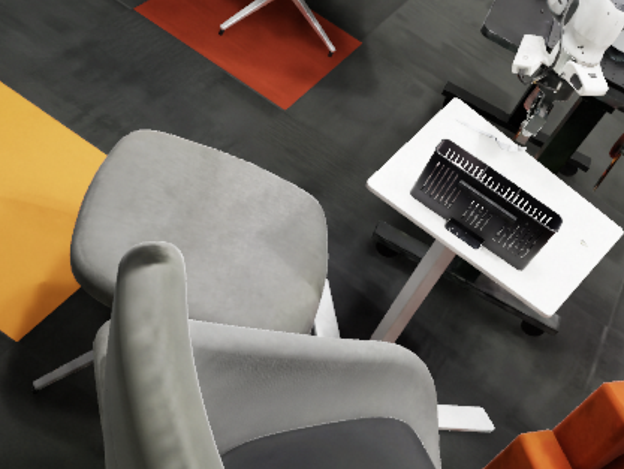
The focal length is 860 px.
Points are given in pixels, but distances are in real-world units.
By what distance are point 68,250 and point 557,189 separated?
115.3 centimetres

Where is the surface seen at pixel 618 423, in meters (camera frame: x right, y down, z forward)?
(0.460, 0.283, 1.277)

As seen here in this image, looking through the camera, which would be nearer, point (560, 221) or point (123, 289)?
point (123, 289)

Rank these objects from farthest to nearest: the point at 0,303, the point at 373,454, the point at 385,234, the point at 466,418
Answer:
the point at 385,234
the point at 466,418
the point at 0,303
the point at 373,454

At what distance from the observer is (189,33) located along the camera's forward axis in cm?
286.1

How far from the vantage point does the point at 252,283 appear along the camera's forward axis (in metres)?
1.661

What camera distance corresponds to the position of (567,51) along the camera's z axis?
160.9 centimetres

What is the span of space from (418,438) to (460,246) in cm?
35.0

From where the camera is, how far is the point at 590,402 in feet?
4.356

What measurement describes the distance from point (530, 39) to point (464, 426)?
38.32 inches

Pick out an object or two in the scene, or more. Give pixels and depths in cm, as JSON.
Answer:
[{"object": "black rack", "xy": [524, 243], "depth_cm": 152.7}]

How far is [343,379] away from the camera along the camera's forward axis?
58.77 inches

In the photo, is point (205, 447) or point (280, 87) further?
point (280, 87)

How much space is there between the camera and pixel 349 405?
1508mm

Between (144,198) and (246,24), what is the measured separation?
1487mm

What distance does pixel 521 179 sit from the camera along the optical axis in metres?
1.765

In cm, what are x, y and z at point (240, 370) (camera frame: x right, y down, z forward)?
(-11.5, 21.8, 137.7)

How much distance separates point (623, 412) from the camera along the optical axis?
1.275 meters
